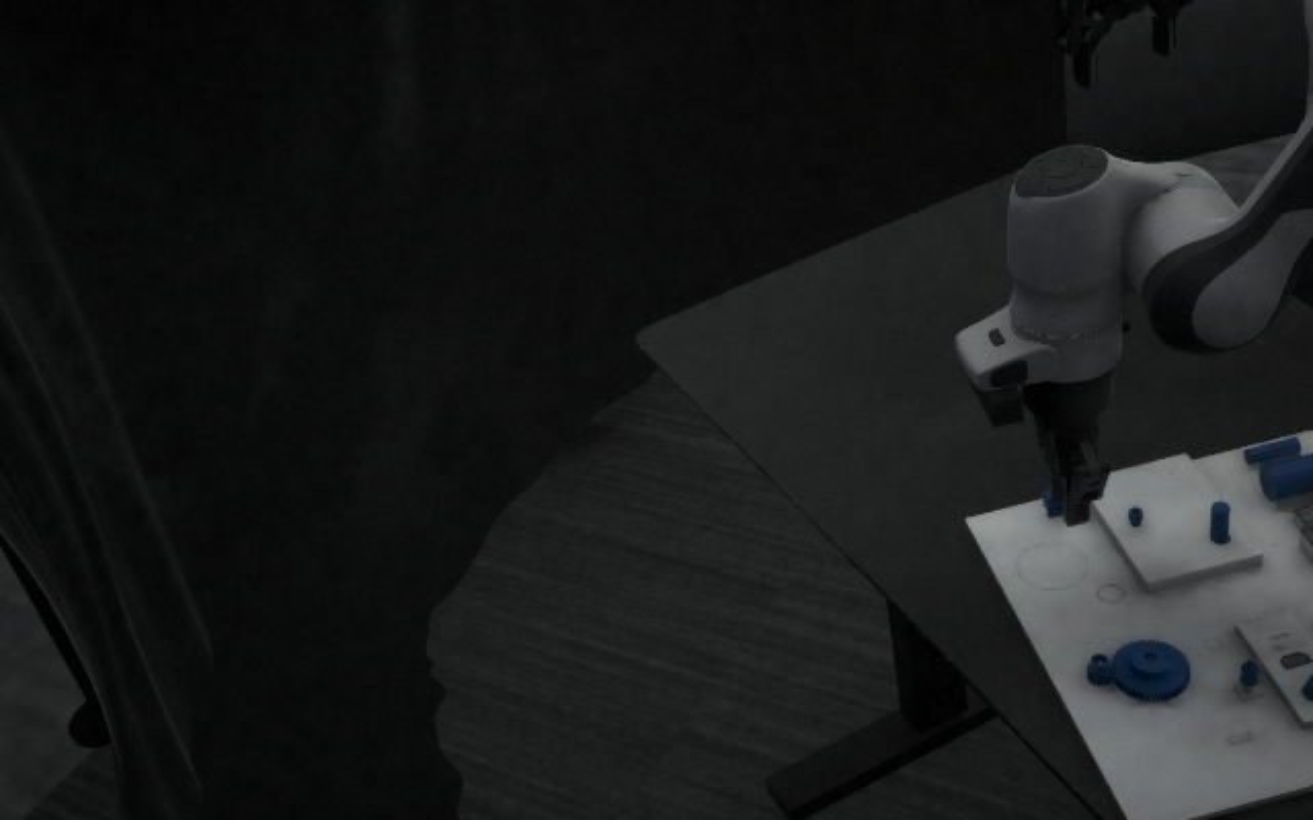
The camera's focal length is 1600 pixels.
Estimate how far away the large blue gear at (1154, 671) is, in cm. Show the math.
Physical size ≈ 5.9 cm
Endpoints: (1114, 671), (1189, 671)
Size in the image = 1189 - 1114 = 75 px
Depth = focal length * physical size / size in the image = 1600 * 5.9 / 75 = 125.9 cm
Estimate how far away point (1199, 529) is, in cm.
143.5
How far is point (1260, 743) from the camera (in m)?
1.255
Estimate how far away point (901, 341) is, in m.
1.784
